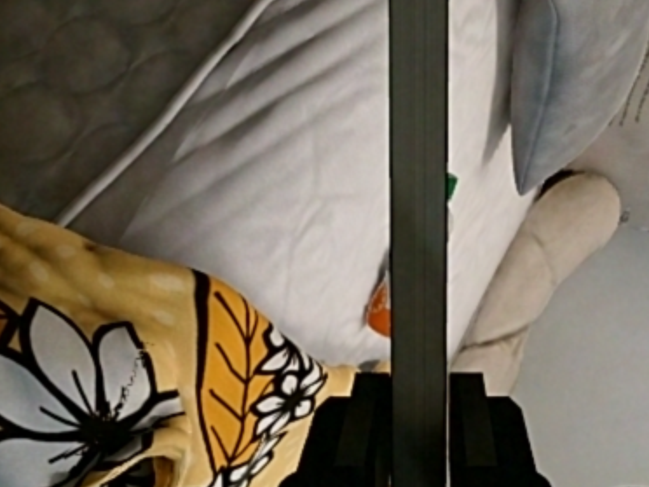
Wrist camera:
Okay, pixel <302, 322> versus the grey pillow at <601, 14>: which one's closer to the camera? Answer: That would be pixel <302, 322>.
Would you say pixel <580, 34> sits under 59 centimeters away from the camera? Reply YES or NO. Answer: NO
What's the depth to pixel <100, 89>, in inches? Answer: Estimated at 25.9 inches.
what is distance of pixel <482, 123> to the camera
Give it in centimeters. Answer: Looks like 101.5 centimeters.
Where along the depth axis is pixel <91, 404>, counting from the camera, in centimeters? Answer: Roughly 46.4 centimeters from the viewpoint.
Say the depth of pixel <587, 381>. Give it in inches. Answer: I'd say 78.5 inches.
